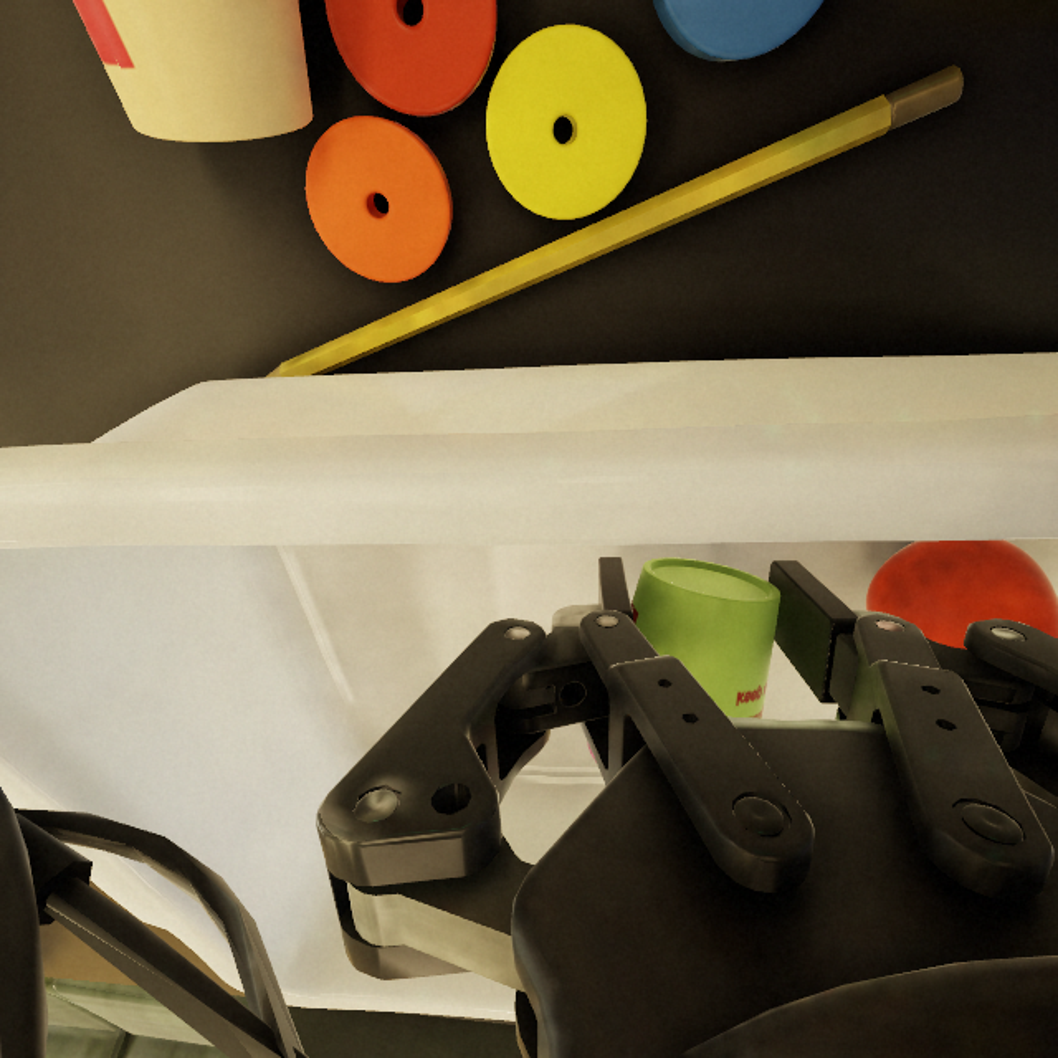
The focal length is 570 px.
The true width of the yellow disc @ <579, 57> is 3.5 cm.
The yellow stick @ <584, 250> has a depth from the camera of 14.5 cm.
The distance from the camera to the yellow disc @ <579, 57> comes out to 12.0 cm.
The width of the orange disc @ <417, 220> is 3.6 cm.
